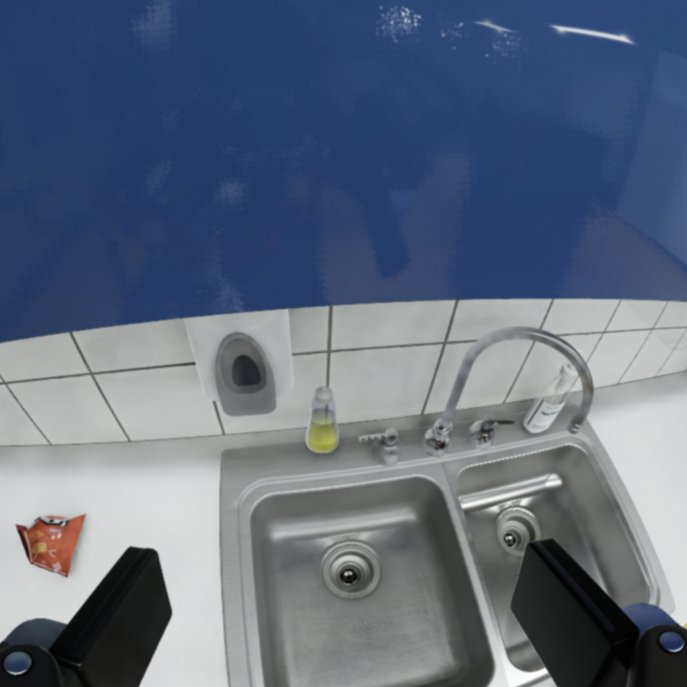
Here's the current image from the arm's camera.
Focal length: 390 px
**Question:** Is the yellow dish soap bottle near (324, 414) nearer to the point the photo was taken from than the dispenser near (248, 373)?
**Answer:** no

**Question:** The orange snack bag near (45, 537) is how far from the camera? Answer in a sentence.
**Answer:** It's roughly 45.2 cm from the lens.

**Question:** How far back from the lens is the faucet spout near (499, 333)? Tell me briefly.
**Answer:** Looks like 52.1 cm.

